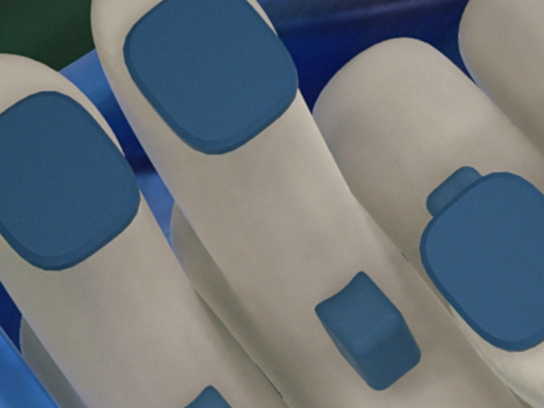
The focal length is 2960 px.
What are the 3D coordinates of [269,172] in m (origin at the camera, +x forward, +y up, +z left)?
(0.460, 0.005, 0.000)

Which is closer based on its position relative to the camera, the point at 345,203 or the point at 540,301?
the point at 540,301

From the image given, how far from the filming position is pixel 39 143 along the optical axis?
43.1cm

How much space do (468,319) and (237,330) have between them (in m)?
0.104

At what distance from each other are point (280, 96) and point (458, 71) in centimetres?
12.4

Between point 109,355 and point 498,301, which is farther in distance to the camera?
point 109,355

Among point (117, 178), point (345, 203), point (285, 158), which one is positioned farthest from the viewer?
point (345, 203)

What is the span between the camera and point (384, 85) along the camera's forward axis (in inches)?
21.42

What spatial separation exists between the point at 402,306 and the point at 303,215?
0.144 ft

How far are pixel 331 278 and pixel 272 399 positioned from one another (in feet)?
0.110

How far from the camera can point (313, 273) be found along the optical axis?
0.490m

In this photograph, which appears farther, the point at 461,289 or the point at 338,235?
the point at 338,235

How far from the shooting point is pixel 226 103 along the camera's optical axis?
436 mm

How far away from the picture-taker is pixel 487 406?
51.7cm

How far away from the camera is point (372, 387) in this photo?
1.649ft

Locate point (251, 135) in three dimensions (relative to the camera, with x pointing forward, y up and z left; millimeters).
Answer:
(436, 10, 3)

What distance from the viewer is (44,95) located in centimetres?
43.3

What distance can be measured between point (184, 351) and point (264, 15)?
63mm

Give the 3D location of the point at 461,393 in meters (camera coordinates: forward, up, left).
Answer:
(0.515, -0.033, -0.033)

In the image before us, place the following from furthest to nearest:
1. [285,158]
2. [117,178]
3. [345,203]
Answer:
[345,203] > [285,158] > [117,178]

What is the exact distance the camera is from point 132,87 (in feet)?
1.452

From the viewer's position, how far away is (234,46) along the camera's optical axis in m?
0.439
